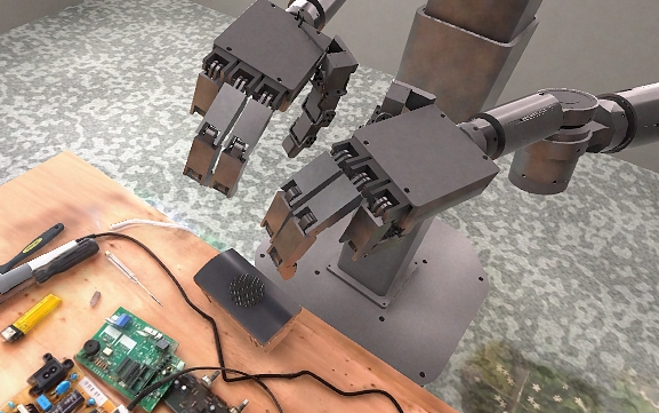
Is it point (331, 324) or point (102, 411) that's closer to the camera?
Looks like point (102, 411).

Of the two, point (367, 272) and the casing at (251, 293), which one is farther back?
Point (367, 272), by depth.

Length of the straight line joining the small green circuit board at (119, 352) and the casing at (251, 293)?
They're about 18.3cm apart.

